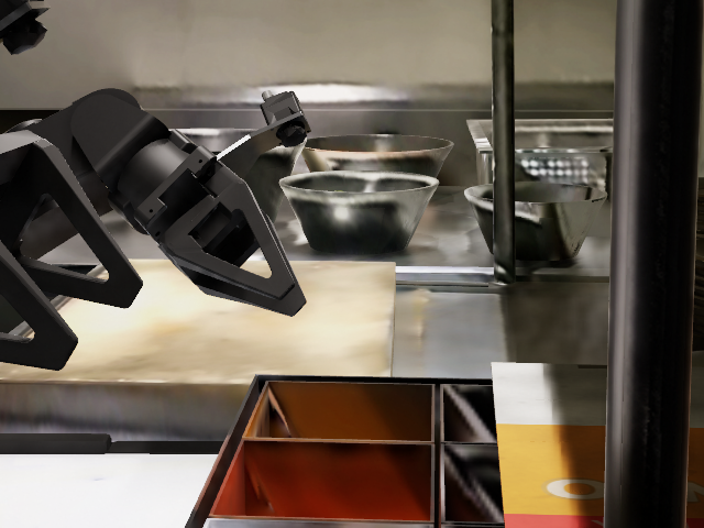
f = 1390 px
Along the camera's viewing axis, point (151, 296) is 4.2 feet out.
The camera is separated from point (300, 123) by 3.1 feet.
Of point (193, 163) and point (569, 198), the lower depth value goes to point (193, 163).
